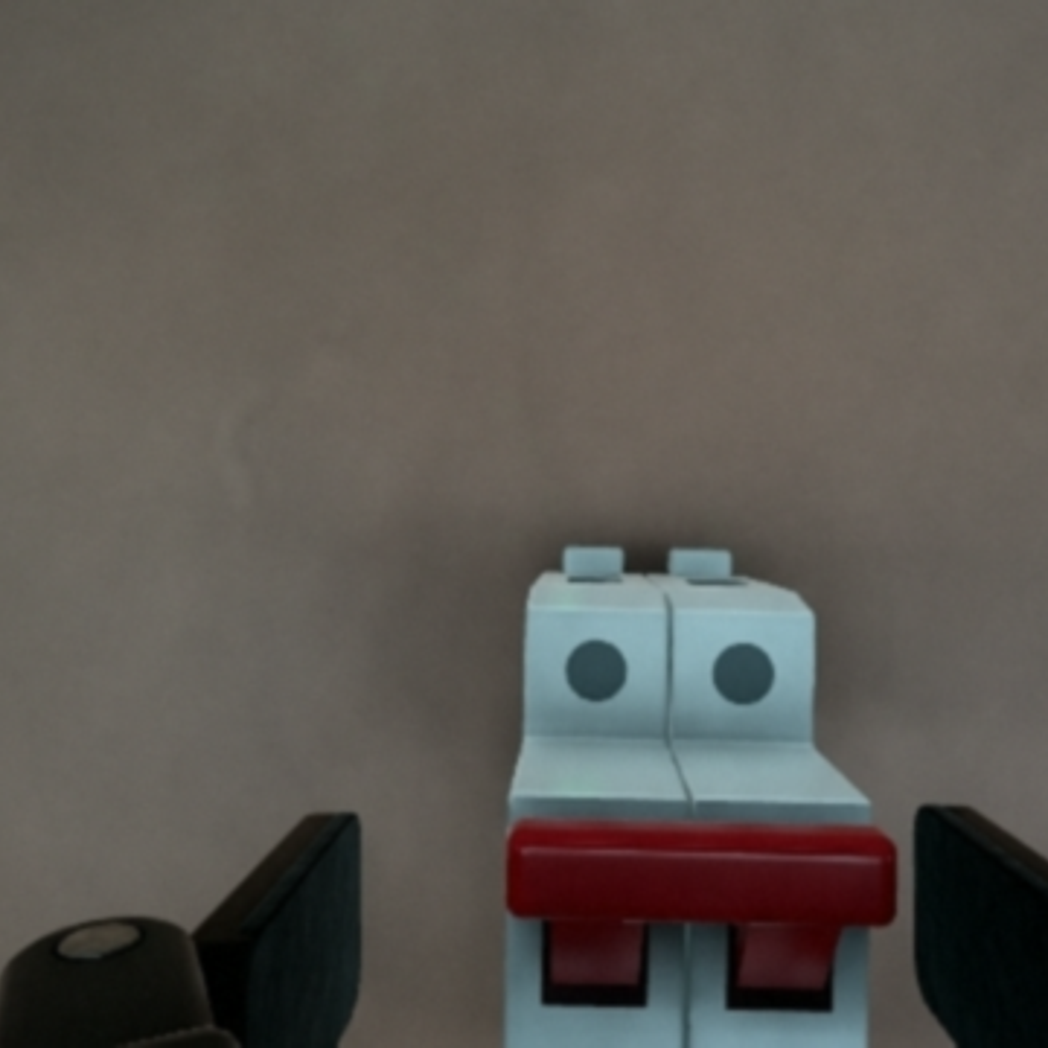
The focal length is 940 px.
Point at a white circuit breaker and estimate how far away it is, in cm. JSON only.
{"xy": [772, 860], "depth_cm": 8.1}
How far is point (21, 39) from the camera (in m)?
0.165
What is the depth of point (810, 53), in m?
0.165
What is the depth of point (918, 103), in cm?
16.5
